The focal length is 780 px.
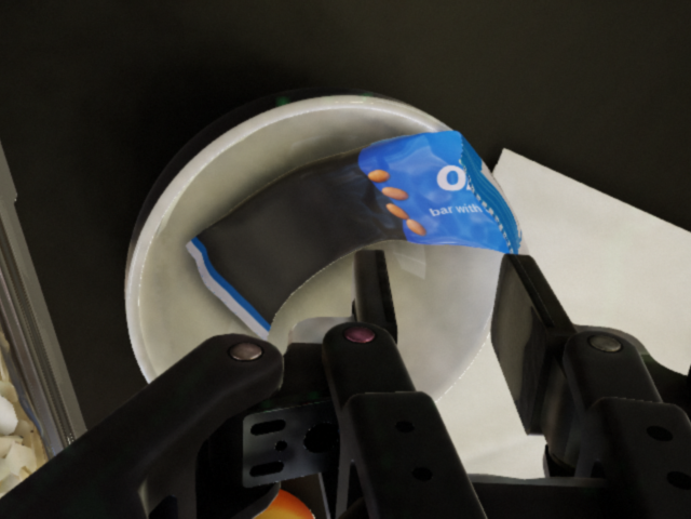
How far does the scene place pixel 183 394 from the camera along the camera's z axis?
110mm

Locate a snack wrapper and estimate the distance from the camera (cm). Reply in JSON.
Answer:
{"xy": [454, 182], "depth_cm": 23.2}

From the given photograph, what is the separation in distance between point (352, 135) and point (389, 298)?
118 mm

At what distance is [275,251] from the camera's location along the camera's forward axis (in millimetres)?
268

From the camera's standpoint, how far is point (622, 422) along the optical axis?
102 millimetres

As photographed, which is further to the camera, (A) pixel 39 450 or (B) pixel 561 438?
(A) pixel 39 450

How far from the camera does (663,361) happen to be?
36.8 centimetres

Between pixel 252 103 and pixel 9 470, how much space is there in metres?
0.138

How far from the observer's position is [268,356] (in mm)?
120

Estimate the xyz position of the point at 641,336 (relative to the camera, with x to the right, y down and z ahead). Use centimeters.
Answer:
(13.6, 3.5, 36.3)

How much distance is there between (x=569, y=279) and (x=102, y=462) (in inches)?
10.72

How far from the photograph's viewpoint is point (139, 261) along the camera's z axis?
20.4 cm

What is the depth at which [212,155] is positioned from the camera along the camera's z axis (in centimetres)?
19.9

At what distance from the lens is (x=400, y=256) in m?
0.279

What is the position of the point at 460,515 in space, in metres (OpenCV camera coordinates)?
(0.012, 0.028, 0.085)

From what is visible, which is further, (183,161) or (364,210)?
(364,210)

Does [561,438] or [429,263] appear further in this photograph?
[429,263]

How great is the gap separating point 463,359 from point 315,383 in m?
0.138
